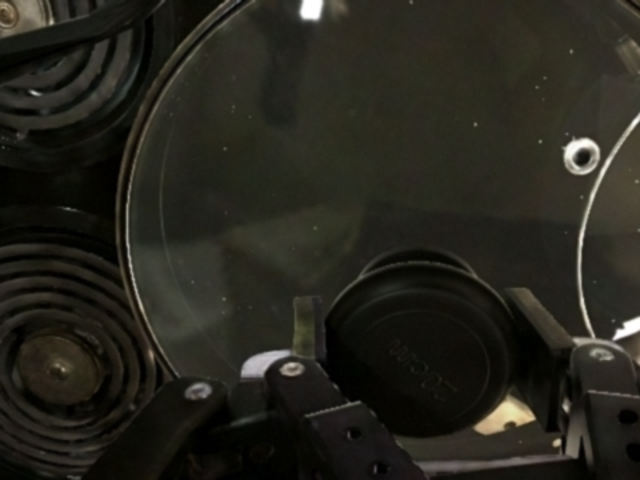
[request] what depth is the stove burner at column 98, row 62 at
(Unit: metres)
[reply] 0.350 m.
[request] How far back from the lens is pixel column 394, row 292 in metres?
[reply] Somewhere near 0.141 m.
[request] depth from camera for pixel column 135, row 438
(Unit: metres)
[reply] Roughly 0.102 m from the viewpoint.
[request] Pixel column 102, row 14: more than 0.048 m from the lens or not? Reply YES or NO.
[reply] YES
